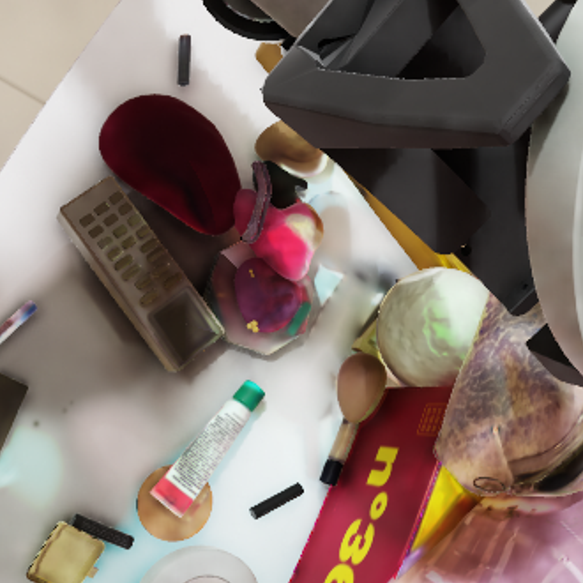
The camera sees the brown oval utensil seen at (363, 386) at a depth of 44 cm.
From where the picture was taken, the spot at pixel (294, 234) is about 42 cm away.
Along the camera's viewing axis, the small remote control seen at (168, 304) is 39 cm out.
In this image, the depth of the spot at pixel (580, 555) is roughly 31 cm.
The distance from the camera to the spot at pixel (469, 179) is 18 cm.
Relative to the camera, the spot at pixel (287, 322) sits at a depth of 44 cm.
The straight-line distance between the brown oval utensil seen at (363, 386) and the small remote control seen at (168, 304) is 16 cm.
